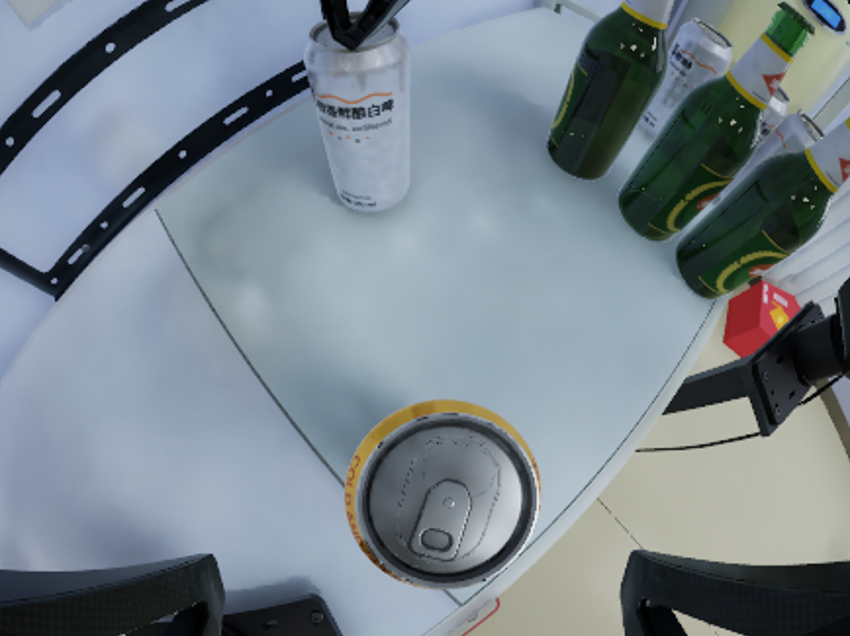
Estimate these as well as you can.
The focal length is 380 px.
1. The black wall bracket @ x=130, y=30, left or right of the fingertips, and how much?
Left 24.8 centimeters.
2. The white can @ x=361, y=87, left or right of the fingertips, and how much?
Left 3.2 centimeters.
3. The green beer bottle @ x=753, y=222, left or right of the fingertips, and how much?
Right 26.1 centimeters.
4. The spot at pixel x=425, y=548, left or right of the fingertips, and how much?
Right 0.2 centimeters.
5. The spot at pixel x=461, y=435, left or right of the fingertips, and how much?
Right 1.3 centimeters.
